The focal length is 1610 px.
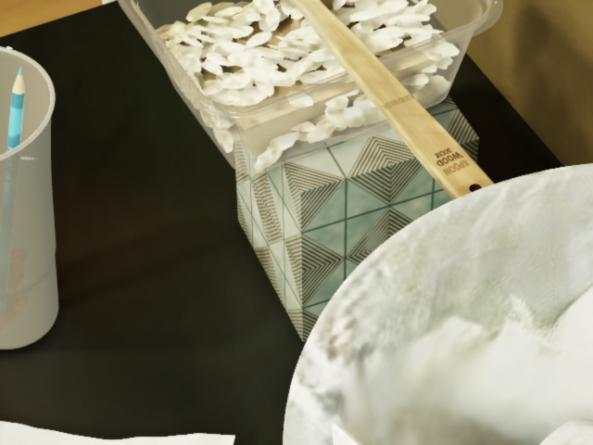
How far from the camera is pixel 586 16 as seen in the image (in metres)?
0.98

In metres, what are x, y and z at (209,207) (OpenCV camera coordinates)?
(-0.057, -0.010, 1.053)

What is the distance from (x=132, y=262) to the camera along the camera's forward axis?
3.349 ft

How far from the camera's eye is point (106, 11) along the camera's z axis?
119.5cm

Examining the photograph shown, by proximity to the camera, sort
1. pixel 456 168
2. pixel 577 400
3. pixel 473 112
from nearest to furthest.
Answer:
pixel 577 400 < pixel 456 168 < pixel 473 112

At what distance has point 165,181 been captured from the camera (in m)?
1.07

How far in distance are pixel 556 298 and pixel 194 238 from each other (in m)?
0.39

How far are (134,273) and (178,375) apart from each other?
0.09 metres

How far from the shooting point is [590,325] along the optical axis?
70.5cm

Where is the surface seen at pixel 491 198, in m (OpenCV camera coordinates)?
(0.081, -0.010, 0.670)

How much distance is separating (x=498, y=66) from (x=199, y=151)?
214 millimetres

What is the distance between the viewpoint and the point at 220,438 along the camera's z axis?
0.89 m

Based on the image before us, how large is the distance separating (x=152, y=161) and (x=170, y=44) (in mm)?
189

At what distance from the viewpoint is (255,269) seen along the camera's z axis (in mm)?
1014

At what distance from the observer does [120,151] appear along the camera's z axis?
1.09m

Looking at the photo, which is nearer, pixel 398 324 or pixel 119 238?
pixel 398 324

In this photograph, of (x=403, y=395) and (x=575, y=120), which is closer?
(x=403, y=395)
